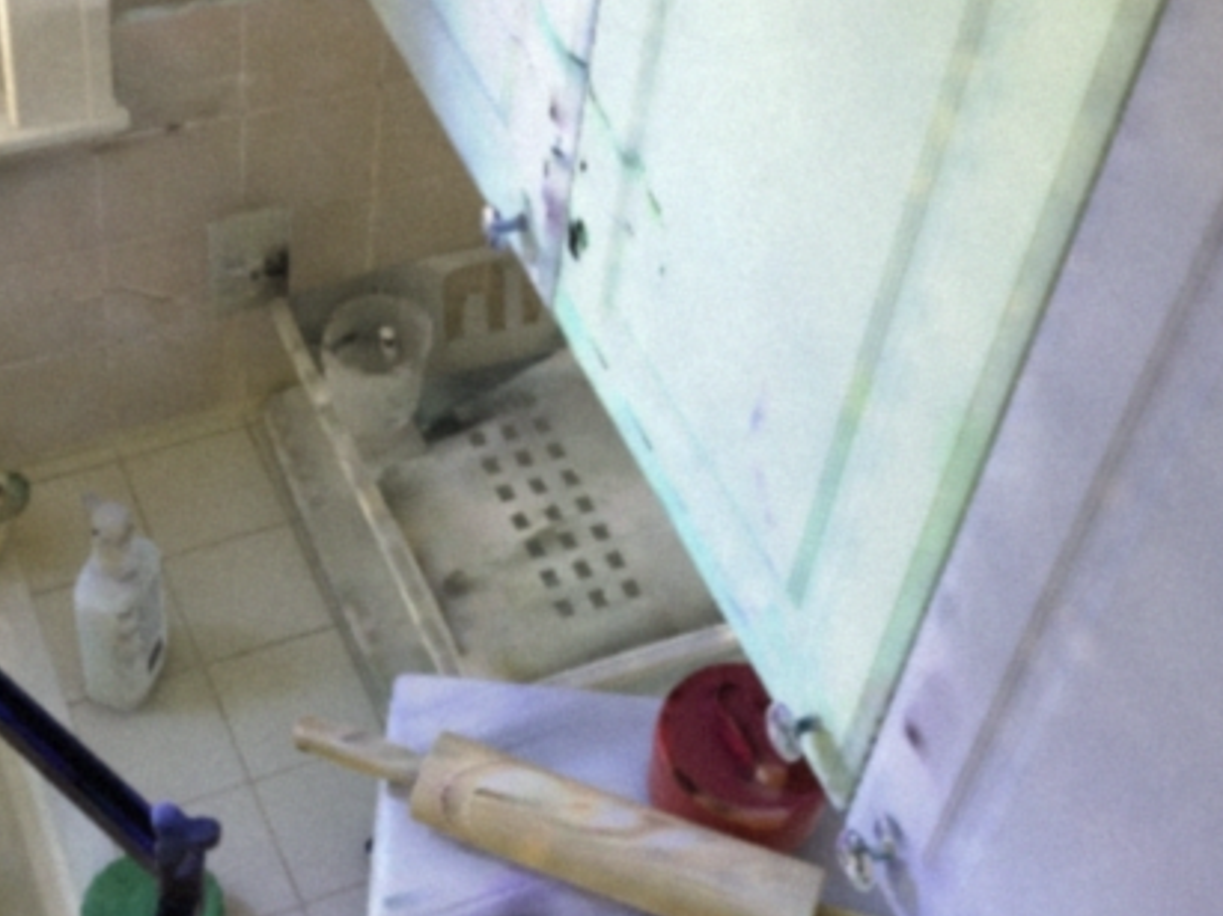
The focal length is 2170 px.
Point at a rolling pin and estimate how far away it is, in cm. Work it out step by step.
Location: (665, 855)
Edge pixels: (594, 891), (628, 800)
Size in the image = sqrt((628 - 594)**2 + (891 - 800)**2) = 97 px
Real size ~ 6.1 cm
Distance = focal length * real size / size in the image = 2170 * 6.1 / 97 = 136.5 cm
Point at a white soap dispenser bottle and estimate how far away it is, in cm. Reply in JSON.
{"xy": [123, 673], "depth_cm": 163.4}
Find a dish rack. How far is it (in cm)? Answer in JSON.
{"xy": [388, 316], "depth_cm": 184.1}
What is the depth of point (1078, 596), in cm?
86.9
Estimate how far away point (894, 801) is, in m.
1.055
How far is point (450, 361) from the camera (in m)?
1.911
